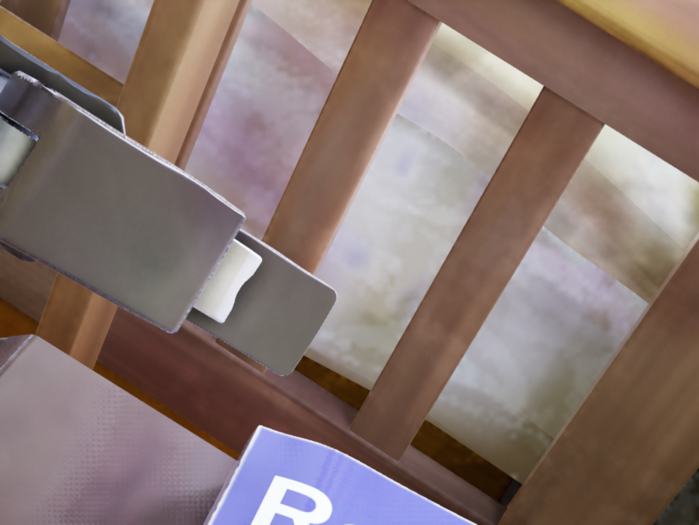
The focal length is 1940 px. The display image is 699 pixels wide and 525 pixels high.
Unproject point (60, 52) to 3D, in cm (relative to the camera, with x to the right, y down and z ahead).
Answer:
(-16.2, -11.8, 108.4)

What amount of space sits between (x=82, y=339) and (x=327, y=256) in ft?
0.518

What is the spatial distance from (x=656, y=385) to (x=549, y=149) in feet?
0.502

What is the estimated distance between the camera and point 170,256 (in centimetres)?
35.8

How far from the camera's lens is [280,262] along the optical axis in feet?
1.331

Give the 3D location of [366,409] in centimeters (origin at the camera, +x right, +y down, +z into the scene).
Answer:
(1.0, 9.1, 120.0)

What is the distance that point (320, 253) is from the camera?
3.750 feet

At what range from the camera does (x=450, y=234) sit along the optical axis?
44.72 inches

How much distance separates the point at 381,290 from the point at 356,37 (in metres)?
0.202

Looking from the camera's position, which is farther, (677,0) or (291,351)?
(677,0)

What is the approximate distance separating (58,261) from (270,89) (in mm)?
804

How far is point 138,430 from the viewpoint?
1.657ft

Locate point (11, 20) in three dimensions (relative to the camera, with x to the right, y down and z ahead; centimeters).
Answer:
(-19.0, -13.6, 108.7)

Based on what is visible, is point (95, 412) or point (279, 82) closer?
point (95, 412)

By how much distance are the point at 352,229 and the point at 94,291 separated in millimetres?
821

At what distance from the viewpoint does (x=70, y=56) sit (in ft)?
3.557

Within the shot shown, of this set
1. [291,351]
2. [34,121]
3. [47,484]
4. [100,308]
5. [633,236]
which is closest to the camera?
[34,121]

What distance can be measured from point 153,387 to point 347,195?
242 mm

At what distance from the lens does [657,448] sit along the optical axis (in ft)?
3.624

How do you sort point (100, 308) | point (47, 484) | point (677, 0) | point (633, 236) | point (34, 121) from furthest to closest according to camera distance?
point (100, 308)
point (633, 236)
point (677, 0)
point (47, 484)
point (34, 121)

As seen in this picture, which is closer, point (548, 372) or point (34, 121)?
point (34, 121)

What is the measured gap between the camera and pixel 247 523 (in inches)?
18.16

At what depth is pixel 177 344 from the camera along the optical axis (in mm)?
1240
